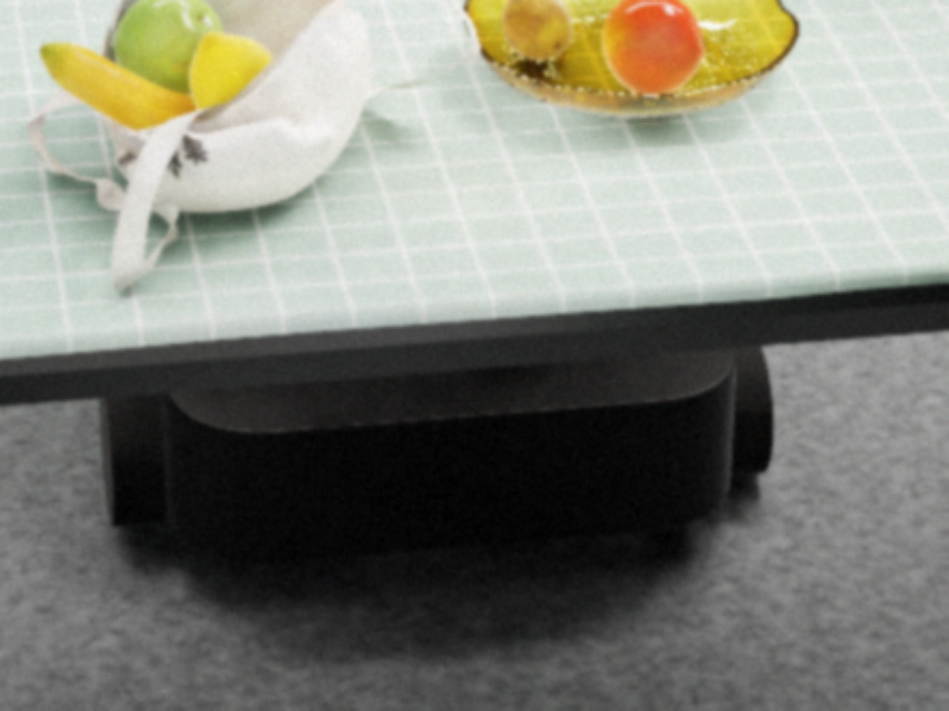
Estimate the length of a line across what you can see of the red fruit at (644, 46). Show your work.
Real span ≈ 7.2 cm
Edges: (607, 65), (696, 21)
Span in the image = √((696 − 607)² + (65 − 21)²) = 99 px
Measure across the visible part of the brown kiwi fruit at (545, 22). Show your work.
Real span ≈ 5.3 cm
Edges: (502, 22), (570, 22)
Span in the image = 570 − 502 = 68 px
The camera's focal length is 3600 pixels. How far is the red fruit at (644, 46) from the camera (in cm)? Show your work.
Distance = focal length × real span / span in the image = 3600 × 7.2 / 99 = 261.8 cm
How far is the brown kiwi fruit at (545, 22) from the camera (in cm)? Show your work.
Distance = focal length × real span / span in the image = 3600 × 5.3 / 68 = 280.6 cm
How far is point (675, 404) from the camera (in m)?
3.32
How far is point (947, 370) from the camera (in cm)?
372.8
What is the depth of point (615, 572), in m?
3.41
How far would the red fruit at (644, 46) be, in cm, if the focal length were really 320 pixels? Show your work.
Distance = focal length × real span / span in the image = 320 × 7.2 / 99 = 23.3 cm
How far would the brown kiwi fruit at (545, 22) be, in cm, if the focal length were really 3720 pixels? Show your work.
Distance = focal length × real span / span in the image = 3720 × 5.3 / 68 = 289.9 cm
